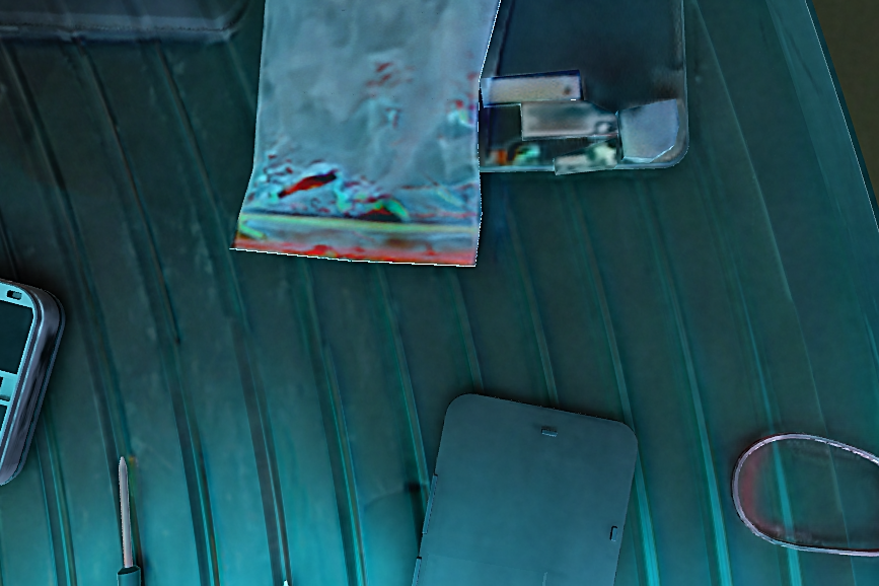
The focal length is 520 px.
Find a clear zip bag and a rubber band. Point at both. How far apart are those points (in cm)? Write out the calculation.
Clear zip bag: at (332, 85), depth ≈ 14.8 cm
Rubber band: at (734, 488), depth ≈ 14.9 cm
Difference in the image plane ≈ 16.4 cm
Depth difference = 14.9 - 14.8 = 0.1 cm
Distance = √(difference in the image plane² + depth difference²) = √(16.4² + 0.1²) = 16.4 cm
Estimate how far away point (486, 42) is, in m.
0.15
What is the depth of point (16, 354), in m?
0.14
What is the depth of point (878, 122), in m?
0.16
